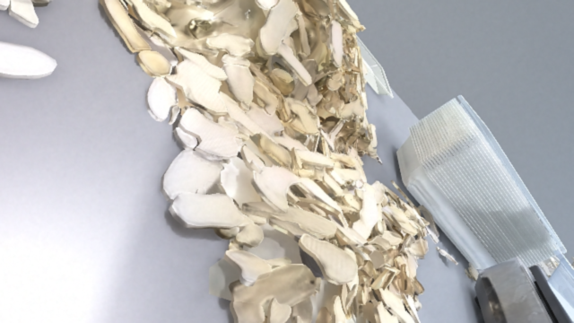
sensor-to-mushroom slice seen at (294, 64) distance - 287 millimetres.
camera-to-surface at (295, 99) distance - 319 millimetres.
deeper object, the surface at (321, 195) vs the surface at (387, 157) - The surface at (387, 157).
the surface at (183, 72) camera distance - 224 millimetres.
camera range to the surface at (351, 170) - 343 millimetres.
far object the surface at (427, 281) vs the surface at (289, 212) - The surface at (427, 281).
